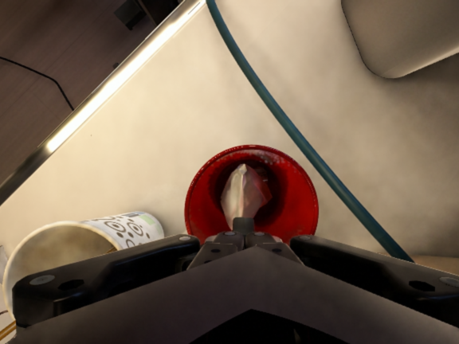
Prompt: sideways offset the cable seen at (307, 146) vs gripper
I need it in cm. Just the number. Count right as positive.
Response: 4.7

Prompt: For the fingertips to meet the point at (369, 84), what sideways, vertical and forward/back shift is required? I need it in cm. Just the number. Count right and down and forward as positive.
Response: [13.5, -12.4, 13.1]

Prompt: Alignment to the crumpled packet seen at (237, 197), two components please: lateral and vertical. I need it in cm. Just the number. Count right and down as positive.
Response: [-0.5, -1.6]

Prompt: What would it take, sideways and vertically, for the arm to point at the point at (168, 153)? I need it in cm. Just the number. Positive means right and down.
Response: [-8.1, -5.0]

Prompt: How far in the gripper's pointing direction does the crumpled packet seen at (237, 197) lie beyond the fingertips? I need it in cm. Just the number.
Response: 4.1

Prompt: Going 2 centimeters along the direction the fingers point: short of the cable seen at (307, 146) still? Answer yes or no.
Response: Yes

